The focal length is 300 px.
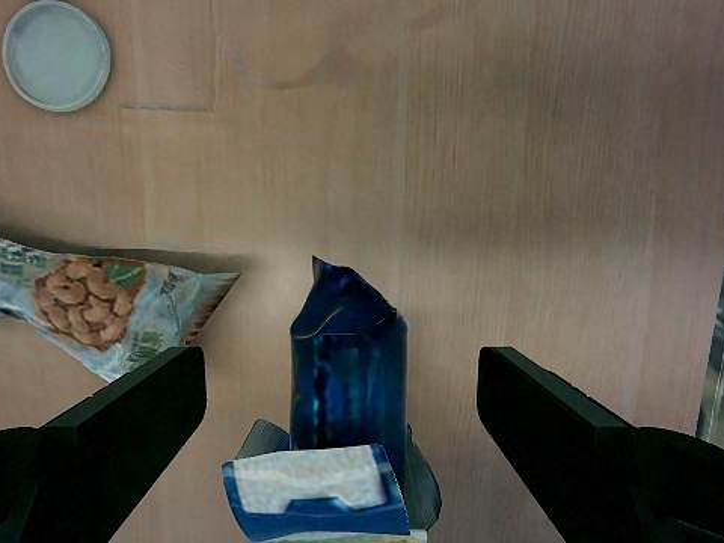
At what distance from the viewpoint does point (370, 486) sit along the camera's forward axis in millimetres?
82

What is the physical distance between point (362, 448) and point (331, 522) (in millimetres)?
23

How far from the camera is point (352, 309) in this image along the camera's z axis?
9.9 centimetres

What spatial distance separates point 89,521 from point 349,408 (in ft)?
0.207

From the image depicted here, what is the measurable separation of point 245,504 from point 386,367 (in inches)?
2.24

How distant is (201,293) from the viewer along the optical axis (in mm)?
186

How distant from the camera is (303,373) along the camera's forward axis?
0.330 ft

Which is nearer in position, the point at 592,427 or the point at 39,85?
the point at 592,427

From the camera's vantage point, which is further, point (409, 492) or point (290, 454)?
point (409, 492)

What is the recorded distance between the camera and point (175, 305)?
184 mm

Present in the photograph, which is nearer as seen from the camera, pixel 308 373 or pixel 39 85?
pixel 308 373

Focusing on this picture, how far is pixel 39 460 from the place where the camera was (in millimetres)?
39

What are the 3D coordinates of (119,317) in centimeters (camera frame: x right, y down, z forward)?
(-15.3, 2.9, 18.3)

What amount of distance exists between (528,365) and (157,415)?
0.268 feet

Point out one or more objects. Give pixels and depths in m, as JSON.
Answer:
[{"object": "white round disc", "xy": [42, 47], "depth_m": 0.199}, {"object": "silver snack bag", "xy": [119, 309], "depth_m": 0.183}]

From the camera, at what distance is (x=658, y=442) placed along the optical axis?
44 millimetres

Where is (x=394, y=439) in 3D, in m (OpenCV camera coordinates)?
(0.011, 0.057, 0.103)

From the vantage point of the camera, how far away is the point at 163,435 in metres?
0.064
